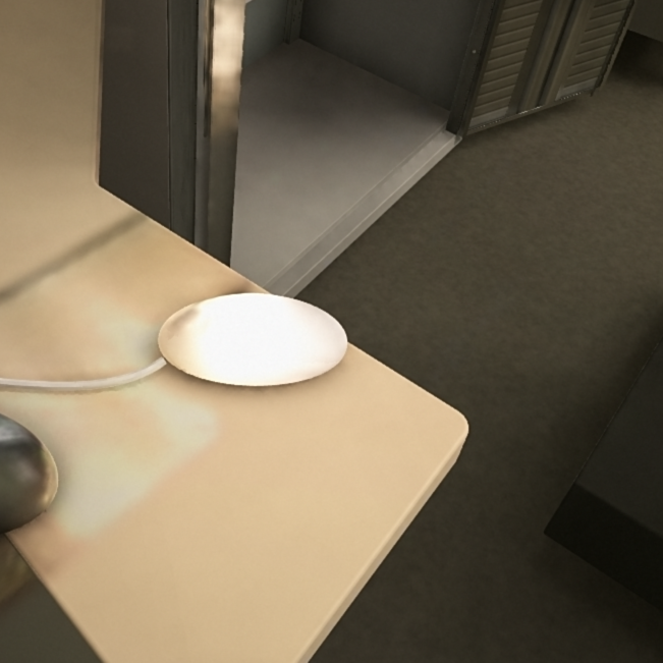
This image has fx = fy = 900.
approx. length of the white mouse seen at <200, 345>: 90 mm
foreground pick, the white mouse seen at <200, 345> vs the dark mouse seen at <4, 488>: The dark mouse
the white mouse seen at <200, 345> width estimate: 45 mm
